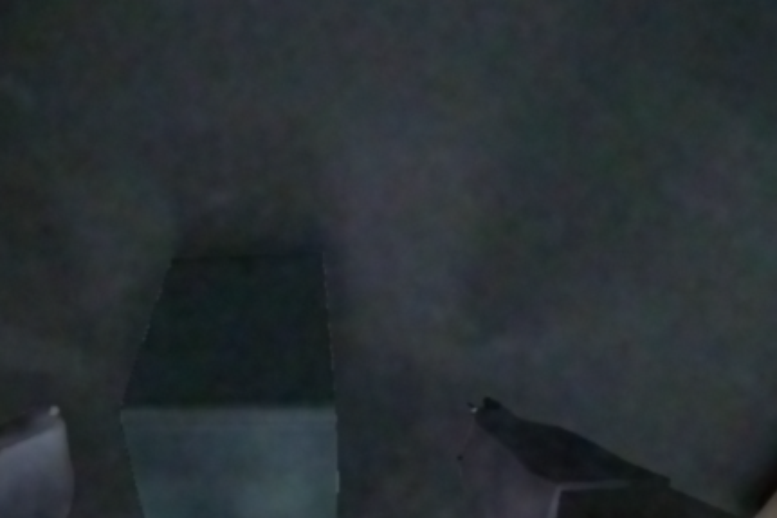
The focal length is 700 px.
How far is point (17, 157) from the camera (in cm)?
8.9
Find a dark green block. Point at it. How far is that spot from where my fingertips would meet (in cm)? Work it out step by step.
Where the fingertips would meet: at (262, 474), depth: about 8.5 cm
Dark green block: at (202, 461), depth: about 6.8 cm
Ahead = object depth - fingertip depth = 6.8 - 8.5 = -1.7 cm
Right of the fingertips: about -0.5 cm
Down from the fingertips: about -0.5 cm
Distance = sqrt(ahead^2 + right^2 + down^2) = sqrt((-1.7)^2 + (-0.5)^2 + (-0.5)^2) = 1.8 cm
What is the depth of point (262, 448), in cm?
6.7
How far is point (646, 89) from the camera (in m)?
0.085
